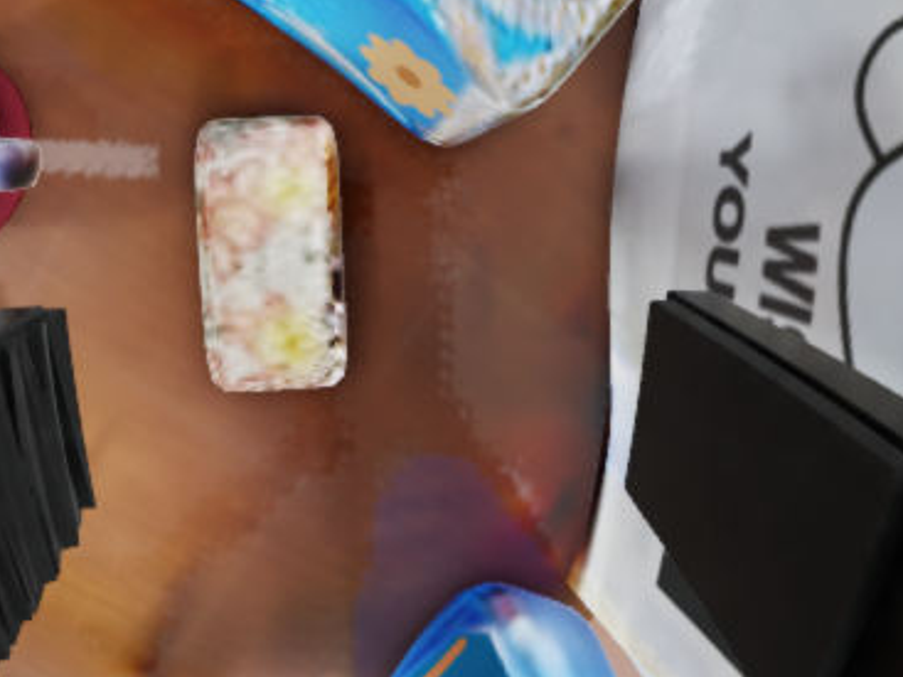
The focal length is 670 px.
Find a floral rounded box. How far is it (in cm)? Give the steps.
Pixel: (264, 326)
Opposite edges: (264, 118), (277, 388)
Span in the image = √((277 - 264)² + (388 - 118)²) = 270 px
Actual span ≈ 10.2 cm
Distance = focal length · actual span / span in the image = 670 · 10.2 / 270 = 25.3 cm
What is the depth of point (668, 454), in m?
0.072
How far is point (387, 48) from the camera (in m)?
0.209
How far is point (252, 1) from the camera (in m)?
0.221
